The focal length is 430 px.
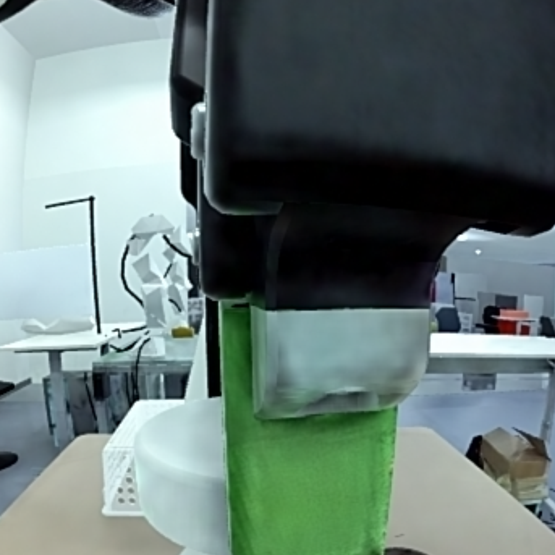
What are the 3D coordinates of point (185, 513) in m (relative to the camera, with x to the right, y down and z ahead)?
(-0.015, 0.037, 0.060)

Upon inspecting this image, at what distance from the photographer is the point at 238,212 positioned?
0.026m

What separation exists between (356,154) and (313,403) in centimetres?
3.2

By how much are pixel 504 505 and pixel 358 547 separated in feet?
1.534

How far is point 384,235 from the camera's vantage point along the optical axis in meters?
0.033

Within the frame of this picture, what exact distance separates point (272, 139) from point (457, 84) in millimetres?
12

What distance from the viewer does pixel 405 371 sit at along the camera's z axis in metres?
0.039

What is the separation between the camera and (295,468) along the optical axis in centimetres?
4.8

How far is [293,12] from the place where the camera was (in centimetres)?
2.1

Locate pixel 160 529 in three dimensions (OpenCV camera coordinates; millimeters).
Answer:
(-21, 44, 64)

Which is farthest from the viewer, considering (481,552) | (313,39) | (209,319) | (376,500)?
(481,552)

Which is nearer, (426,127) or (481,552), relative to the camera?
(426,127)

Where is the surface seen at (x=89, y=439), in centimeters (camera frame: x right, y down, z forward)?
(-30.4, 24.9, 60.2)

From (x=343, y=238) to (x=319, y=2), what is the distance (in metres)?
0.018

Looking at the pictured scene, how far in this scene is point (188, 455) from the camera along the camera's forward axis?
6.8 cm

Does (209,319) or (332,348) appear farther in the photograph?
(209,319)

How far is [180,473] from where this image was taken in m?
0.061

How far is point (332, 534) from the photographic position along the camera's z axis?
4.8cm

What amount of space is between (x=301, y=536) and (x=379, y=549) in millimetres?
12

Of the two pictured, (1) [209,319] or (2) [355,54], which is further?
(1) [209,319]

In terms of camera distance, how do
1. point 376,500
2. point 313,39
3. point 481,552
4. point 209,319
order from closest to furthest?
point 313,39, point 376,500, point 209,319, point 481,552

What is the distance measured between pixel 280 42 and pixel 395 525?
44.7cm

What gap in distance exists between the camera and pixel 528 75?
0.024 m
